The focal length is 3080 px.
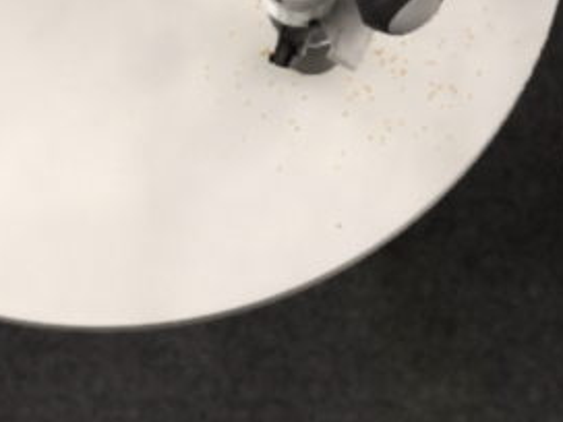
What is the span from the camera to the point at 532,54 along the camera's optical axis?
3.927 metres

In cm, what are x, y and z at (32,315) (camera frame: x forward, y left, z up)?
(382.4, 31.0, -13.0)

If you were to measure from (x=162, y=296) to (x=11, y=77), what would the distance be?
354mm

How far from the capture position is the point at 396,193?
12.694ft

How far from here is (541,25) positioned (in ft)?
12.927

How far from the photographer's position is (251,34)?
12.937 feet

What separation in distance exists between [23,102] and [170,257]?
28.2 centimetres

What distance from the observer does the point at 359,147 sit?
3890 mm

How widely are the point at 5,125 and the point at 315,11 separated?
0.516 m

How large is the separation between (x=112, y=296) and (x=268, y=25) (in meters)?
0.411

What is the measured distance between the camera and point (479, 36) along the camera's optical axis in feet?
12.917

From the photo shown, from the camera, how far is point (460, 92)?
391.2 centimetres

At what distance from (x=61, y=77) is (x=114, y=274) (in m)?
0.274

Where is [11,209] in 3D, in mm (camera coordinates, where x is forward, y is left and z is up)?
(3870, 339, 1)

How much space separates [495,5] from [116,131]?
0.512 m

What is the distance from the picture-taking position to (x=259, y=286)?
3832mm

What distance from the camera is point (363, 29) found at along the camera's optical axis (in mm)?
3629

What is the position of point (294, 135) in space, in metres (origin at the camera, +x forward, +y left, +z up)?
(3.897, -0.017, 0.096)
